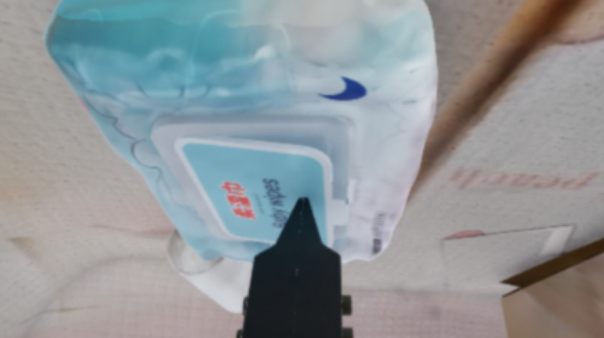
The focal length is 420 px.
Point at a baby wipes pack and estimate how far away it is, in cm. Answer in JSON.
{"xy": [357, 82], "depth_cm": 11.2}
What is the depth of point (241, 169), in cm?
13.9
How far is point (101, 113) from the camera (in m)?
0.13
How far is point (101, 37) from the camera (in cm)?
10.6
